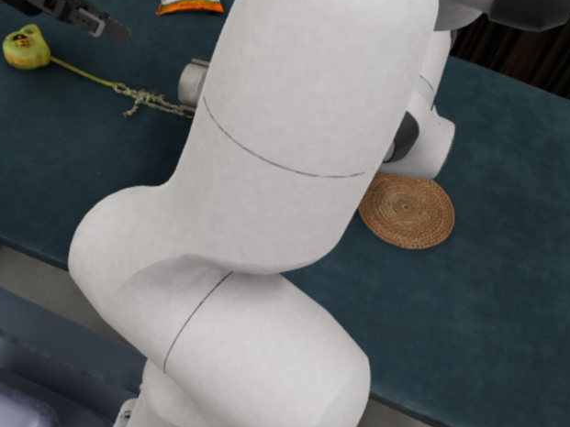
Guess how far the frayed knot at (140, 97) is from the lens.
1071 mm

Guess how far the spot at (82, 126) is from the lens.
1029 mm

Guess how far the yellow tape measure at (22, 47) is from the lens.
1056 mm

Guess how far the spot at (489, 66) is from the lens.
1595 mm

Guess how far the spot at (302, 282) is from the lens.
933 mm

